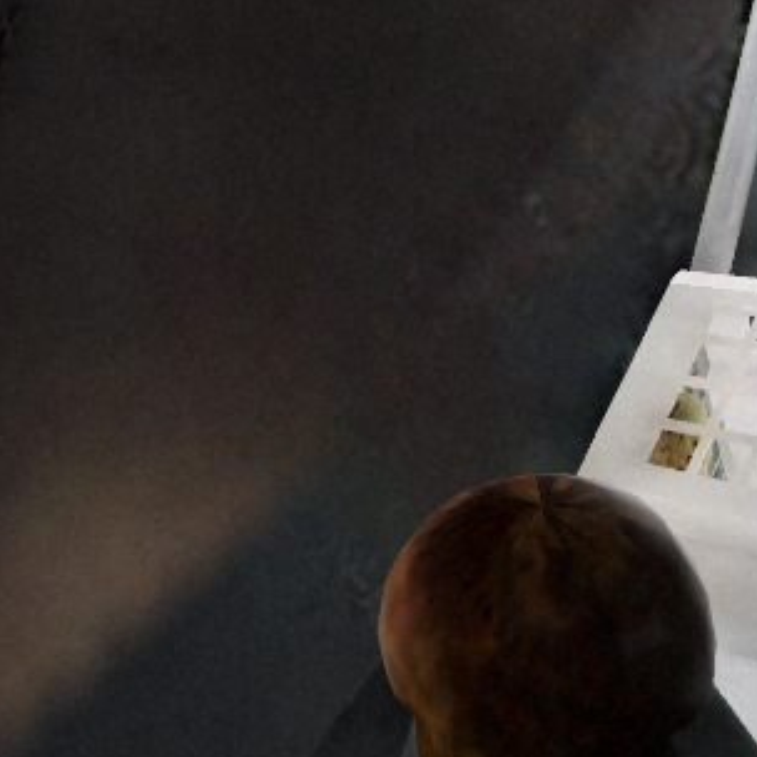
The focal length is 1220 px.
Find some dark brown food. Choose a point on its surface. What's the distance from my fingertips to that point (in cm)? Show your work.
Where the fingertips would meet: at (537, 685), depth ≈ 10.6 cm
Dark brown food: at (583, 668), depth ≈ 8.1 cm
Ahead = object depth − fingertip depth = 8.1 − 10.6 = -2.5 cm
Right of the fingertips ≈ 0.3 cm
Down from the fingertips ≈ -1.1 cm
Total distance = √(ahead² + right² + down²) = √((-2.5)² + 0.3² + (-1.1)²) = 2.7 cm
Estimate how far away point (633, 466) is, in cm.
40.5
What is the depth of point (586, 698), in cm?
8.0
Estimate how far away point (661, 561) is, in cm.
8.6
